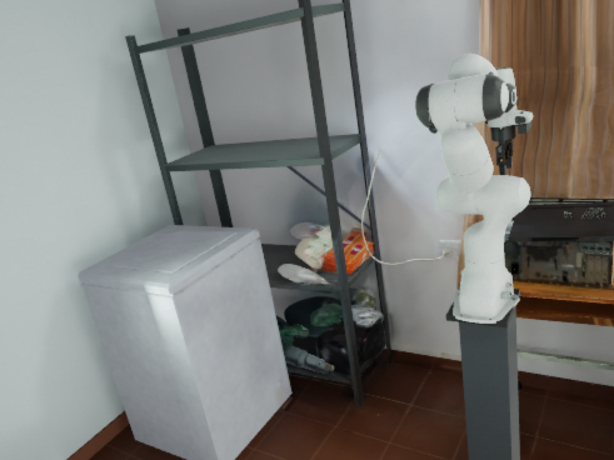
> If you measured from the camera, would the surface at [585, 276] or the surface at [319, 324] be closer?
The surface at [585, 276]
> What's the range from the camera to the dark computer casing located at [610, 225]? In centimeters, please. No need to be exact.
183 centimetres
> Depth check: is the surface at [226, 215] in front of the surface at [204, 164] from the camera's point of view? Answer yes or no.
No
